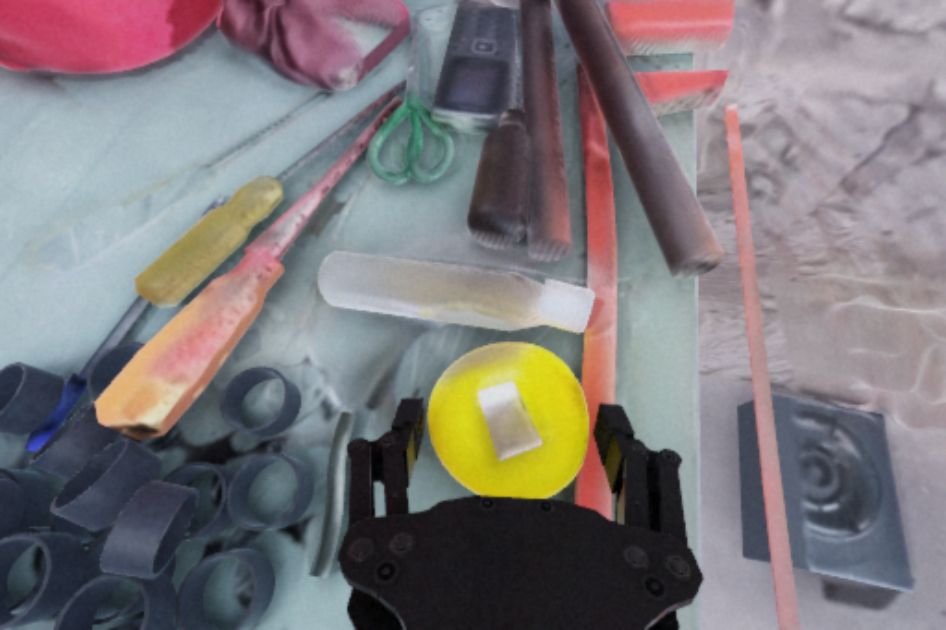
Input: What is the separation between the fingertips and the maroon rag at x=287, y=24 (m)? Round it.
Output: 0.29
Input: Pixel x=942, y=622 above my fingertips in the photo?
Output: Nope
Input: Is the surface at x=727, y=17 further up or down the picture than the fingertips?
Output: Up
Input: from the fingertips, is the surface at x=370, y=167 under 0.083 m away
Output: Nope
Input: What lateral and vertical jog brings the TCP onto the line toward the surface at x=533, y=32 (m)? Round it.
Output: 0.02 right, then 0.15 up
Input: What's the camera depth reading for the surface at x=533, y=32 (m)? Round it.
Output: 0.27
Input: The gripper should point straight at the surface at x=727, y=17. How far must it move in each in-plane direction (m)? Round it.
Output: 0.16 right, then 0.17 up
